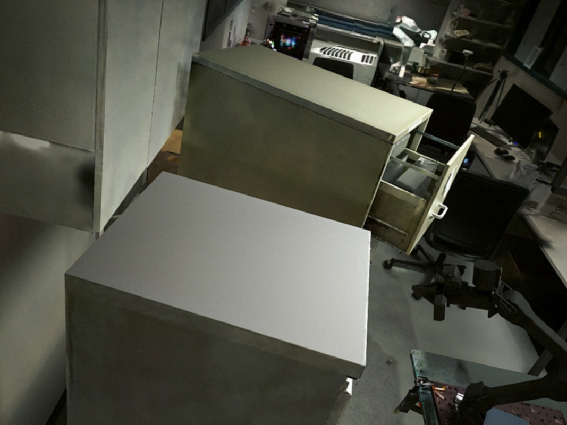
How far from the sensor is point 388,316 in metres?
3.239

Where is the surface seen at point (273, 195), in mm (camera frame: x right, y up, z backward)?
(-33, 55, -1574)

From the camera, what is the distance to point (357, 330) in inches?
29.72

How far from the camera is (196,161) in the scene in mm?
1691

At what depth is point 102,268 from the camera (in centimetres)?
74.3

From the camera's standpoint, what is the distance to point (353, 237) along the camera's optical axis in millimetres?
983

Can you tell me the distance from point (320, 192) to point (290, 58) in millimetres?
584

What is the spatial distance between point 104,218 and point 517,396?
3.910 ft

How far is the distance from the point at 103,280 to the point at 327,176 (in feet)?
2.806

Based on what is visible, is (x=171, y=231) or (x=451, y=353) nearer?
(x=171, y=231)

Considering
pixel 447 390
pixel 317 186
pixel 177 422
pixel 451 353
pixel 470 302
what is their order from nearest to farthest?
pixel 177 422 < pixel 470 302 < pixel 317 186 < pixel 447 390 < pixel 451 353

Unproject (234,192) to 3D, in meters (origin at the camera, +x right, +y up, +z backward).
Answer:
(-0.106, 0.043, -1.029)

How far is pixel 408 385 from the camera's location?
9.089 ft

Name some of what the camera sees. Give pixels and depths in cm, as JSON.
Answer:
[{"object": "office chair", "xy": [474, 192], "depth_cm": 312.2}]

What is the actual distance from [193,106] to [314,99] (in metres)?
0.440

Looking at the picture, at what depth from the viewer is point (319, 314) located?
0.766 metres

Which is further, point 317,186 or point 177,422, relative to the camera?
point 317,186

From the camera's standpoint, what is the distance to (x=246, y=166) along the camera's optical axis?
1586mm
